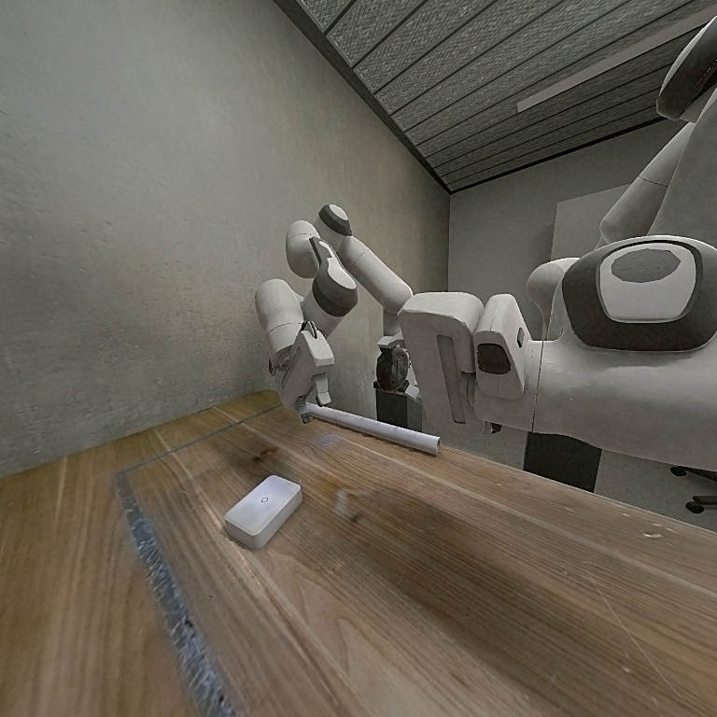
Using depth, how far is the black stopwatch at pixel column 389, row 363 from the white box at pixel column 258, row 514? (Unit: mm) 305 mm.
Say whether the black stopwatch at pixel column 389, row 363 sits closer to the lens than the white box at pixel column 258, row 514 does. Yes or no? Yes.
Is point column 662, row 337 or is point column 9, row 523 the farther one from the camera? Point column 9, row 523.
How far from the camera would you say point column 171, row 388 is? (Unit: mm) 733 mm.
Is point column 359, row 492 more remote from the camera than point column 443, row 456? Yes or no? No.
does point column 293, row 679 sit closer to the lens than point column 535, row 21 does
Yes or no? Yes.
